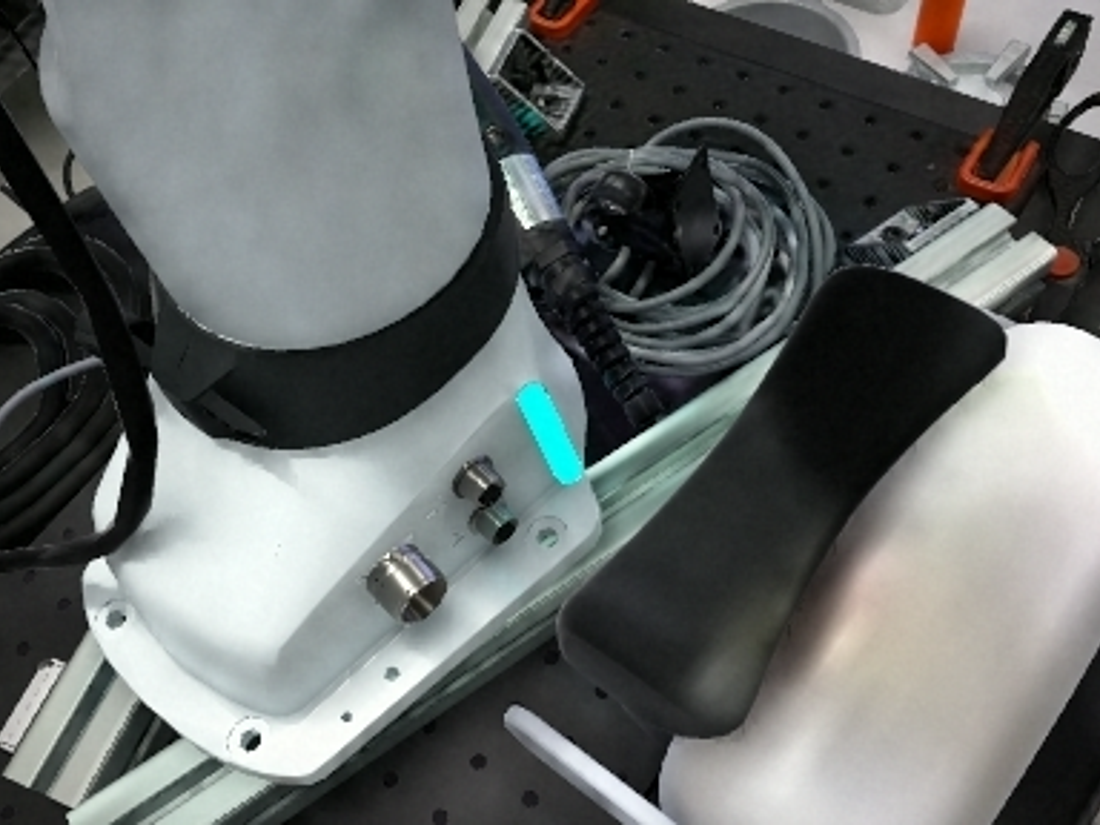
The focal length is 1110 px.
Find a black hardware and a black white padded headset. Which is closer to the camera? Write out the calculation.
Black hardware: pixel (637, 201), depth ~ 53.5 cm
Black white padded headset: pixel (786, 588), depth ~ 28.5 cm
Compare the depths: 28.5 < 53.5
Closer: black white padded headset
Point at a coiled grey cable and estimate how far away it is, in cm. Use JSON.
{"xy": [737, 193], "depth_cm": 53.8}
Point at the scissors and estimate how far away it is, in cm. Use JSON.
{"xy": [1069, 276], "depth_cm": 51.3}
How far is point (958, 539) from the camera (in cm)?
28.5
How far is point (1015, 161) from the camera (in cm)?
54.5
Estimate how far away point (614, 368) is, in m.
0.484
